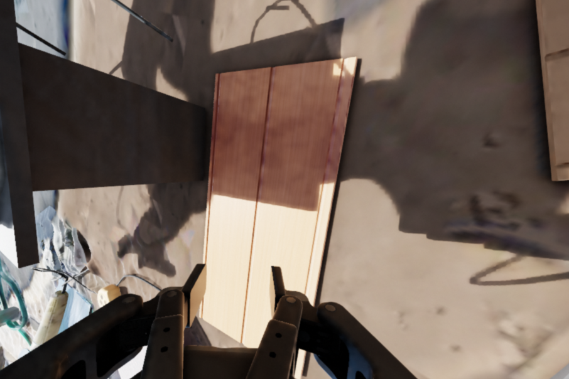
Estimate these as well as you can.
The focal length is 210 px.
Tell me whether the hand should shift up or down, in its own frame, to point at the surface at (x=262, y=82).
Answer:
up
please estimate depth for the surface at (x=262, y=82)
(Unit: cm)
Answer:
30.9
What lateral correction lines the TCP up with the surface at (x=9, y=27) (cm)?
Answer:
left: 15.8
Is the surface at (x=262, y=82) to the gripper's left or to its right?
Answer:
right
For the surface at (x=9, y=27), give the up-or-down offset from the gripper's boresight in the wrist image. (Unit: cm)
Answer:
up: 17.7
